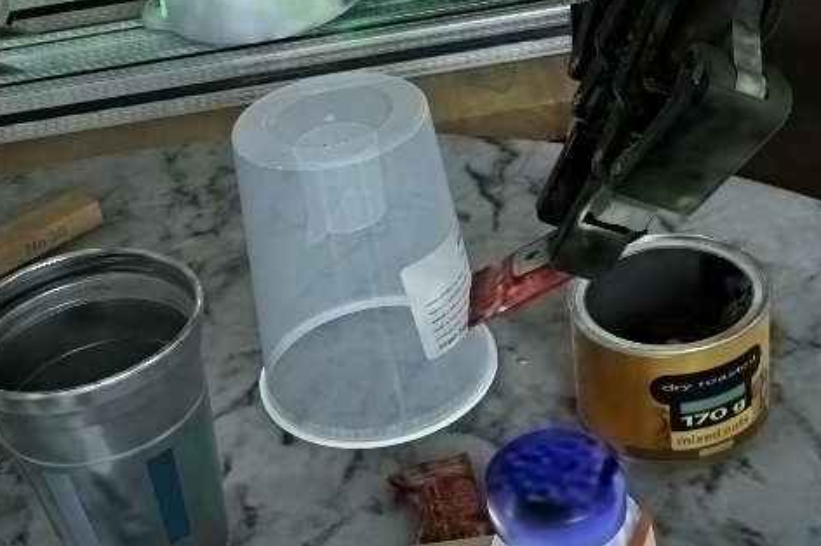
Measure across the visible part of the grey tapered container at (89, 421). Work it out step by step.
Real size ≈ 7.9 cm
Edges: (24, 476), (203, 367)
Size in pixels = sqrt((203 - 24)^2 + (476 - 367)^2) = 210 px
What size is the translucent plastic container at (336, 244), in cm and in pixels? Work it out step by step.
Real size ≈ 16.7 cm
Edges: (297, 81), (399, 443)
Size in pixels = sqrt((399 - 297)^2 + (443 - 81)^2) = 376 px
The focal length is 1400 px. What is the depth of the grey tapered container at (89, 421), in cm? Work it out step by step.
Depth = focal length * real size / size in pixels = 1400 * 7.9 / 210 = 52.7 cm
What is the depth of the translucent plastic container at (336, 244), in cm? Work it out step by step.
Depth = focal length * real size / size in pixels = 1400 * 16.7 / 376 = 62.2 cm
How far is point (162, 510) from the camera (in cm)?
54.0
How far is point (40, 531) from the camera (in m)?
0.616
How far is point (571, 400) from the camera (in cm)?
63.7
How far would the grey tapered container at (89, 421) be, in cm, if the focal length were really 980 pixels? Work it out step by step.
Depth = focal length * real size / size in pixels = 980 * 7.9 / 210 = 36.9 cm
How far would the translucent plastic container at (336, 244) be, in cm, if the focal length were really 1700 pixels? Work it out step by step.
Depth = focal length * real size / size in pixels = 1700 * 16.7 / 376 = 75.5 cm
